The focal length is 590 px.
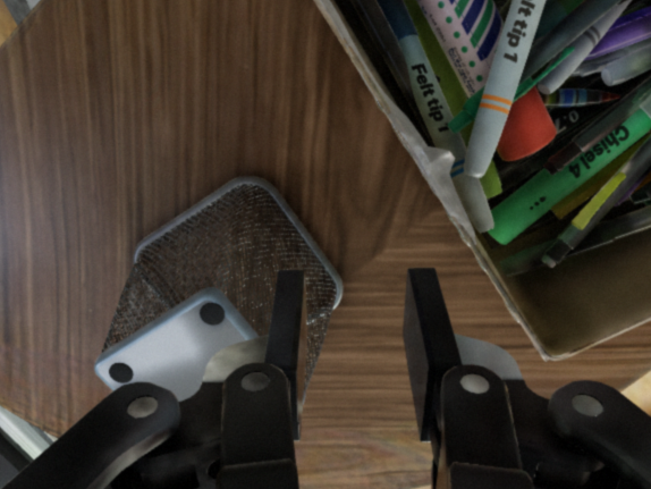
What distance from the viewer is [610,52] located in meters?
0.251

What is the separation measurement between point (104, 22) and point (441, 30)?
6.82 inches

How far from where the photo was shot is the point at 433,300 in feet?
0.436

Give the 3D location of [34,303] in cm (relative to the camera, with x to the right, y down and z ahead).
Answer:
(-18.2, 3.7, 36.9)

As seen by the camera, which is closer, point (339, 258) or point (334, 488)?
point (339, 258)

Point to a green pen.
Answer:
[559, 40]

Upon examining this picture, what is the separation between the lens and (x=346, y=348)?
37.2cm

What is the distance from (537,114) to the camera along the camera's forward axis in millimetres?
243

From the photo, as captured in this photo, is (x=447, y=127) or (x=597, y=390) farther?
(x=447, y=127)

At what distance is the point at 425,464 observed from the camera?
40.7 cm

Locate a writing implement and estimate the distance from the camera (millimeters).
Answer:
[630, 167], 255 millimeters

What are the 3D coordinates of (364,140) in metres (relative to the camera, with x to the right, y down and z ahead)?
(0.021, -0.056, 0.320)

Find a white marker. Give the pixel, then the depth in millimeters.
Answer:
(516,24), 215 millimeters

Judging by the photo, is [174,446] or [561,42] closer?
[174,446]

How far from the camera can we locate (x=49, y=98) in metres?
0.318

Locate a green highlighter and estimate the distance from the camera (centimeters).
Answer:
[535,191], 27.5 centimeters

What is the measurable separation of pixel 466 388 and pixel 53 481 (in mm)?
69

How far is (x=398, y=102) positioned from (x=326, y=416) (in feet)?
0.696

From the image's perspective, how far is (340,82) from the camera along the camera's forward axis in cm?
30.8

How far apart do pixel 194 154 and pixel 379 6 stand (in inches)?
5.35

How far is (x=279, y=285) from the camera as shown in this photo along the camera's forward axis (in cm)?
13.9
